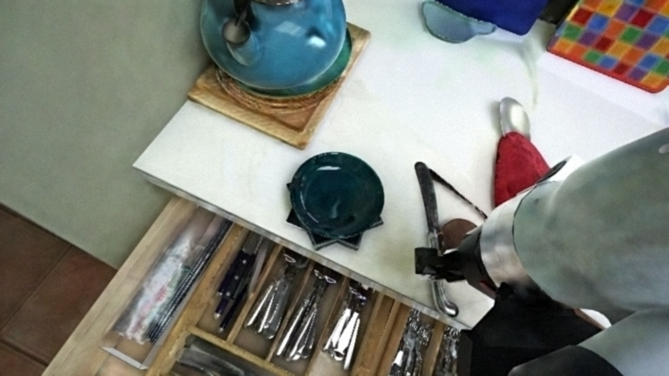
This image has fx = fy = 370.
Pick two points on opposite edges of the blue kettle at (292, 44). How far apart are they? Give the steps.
Real size ≈ 18.9 cm
Opposite edges: (204, 44), (342, 44)
Size in the image = 342 - 204 = 138 px
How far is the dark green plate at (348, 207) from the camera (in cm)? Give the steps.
Real size ≈ 12.7 cm
Opposite edges: (290, 195), (384, 195)
Size in the image = 384 - 290 = 94 px
Distance from the camera = focal length × real size / size in the image = 370 × 12.7 / 94 = 50.0 cm
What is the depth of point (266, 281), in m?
0.650
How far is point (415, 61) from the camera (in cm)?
66.4
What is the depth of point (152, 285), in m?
0.596
